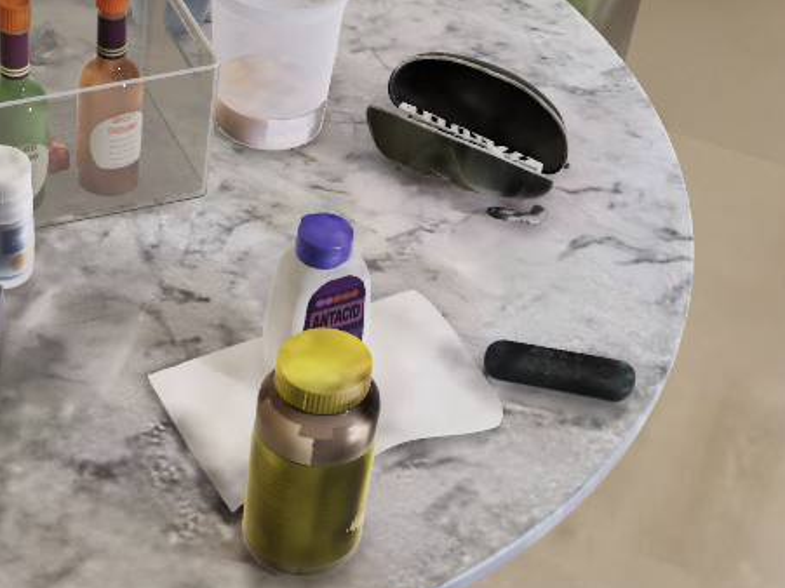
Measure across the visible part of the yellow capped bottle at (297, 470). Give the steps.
True size ≈ 7.7 cm
Edge pixels: (249, 464), (368, 480)
Apparent size = √((368 − 249)² + (480 − 464)²) = 120 px
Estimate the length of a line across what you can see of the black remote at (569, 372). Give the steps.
True size ≈ 10.9 cm
Edge pixels: (483, 355), (635, 385)
Apparent size = √((635 − 483)² + (385 − 355)²) = 155 px
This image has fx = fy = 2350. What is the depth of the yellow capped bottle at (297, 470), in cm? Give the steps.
Distance = focal length × true size / apparent size = 2350 × 7.7 / 120 = 150.8 cm
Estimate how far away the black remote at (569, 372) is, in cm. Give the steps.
Distance = focal length × true size / apparent size = 2350 × 10.9 / 155 = 165.3 cm
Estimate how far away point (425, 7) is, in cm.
202.1
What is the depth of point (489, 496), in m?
1.60
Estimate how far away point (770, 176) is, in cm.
307.7
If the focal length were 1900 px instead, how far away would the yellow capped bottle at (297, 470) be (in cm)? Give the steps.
Distance = focal length × true size / apparent size = 1900 × 7.7 / 120 = 121.9 cm
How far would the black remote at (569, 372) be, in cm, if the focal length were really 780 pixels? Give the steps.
Distance = focal length × true size / apparent size = 780 × 10.9 / 155 = 54.9 cm
